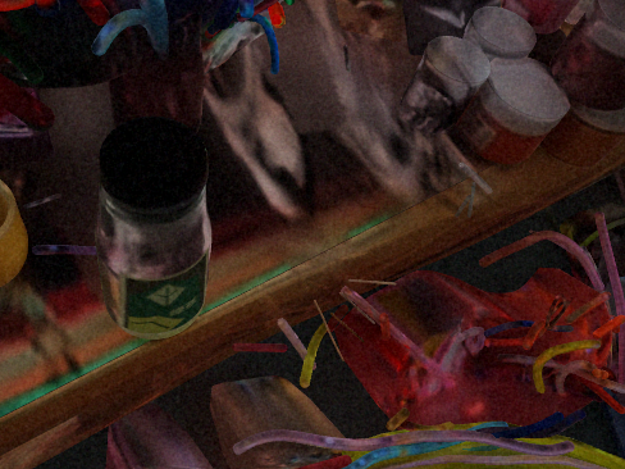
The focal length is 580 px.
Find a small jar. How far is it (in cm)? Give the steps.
Pixel: (518, 33)
Opposite edges: (474, 12), (526, 57)
Size in pixels = sqrt((526 - 474)^2 + (57 - 12)^2) = 69 px
Physical size: about 5.2 cm
Distance = focal length * physical size / size in pixels = 580 * 5.2 / 69 = 43.7 cm
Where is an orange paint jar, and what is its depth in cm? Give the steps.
Pixel: (525, 92)
Opposite edges: (488, 160), (542, 63)
Size in pixels = sqrt((542 - 488)^2 + (160 - 63)^2) = 111 px
Physical size: about 8.3 cm
Distance = focal length * physical size / size in pixels = 580 * 8.3 / 111 = 43.4 cm
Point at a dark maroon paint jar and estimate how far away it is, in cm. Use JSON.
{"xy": [593, 59], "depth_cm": 40.3}
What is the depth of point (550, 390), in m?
0.446
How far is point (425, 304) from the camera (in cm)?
48.1
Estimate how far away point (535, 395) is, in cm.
44.5
